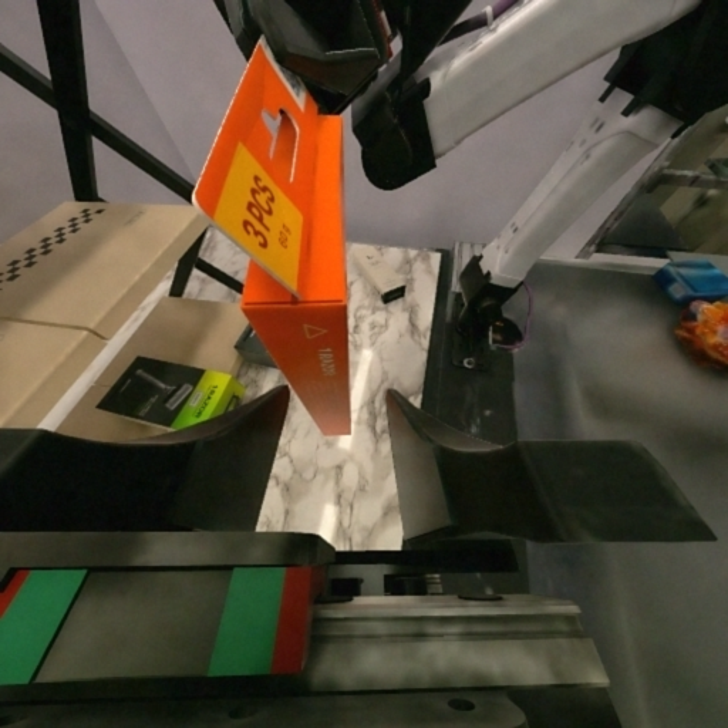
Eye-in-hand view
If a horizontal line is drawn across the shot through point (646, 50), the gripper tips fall below it.
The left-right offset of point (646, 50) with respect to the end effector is 26 centimeters to the right.
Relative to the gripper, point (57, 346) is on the left.
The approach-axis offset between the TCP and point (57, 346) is 8 centimeters.
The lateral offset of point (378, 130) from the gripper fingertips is 3 centimeters to the right.
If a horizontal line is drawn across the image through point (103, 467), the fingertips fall above it.
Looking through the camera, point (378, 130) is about 20 centimeters away.
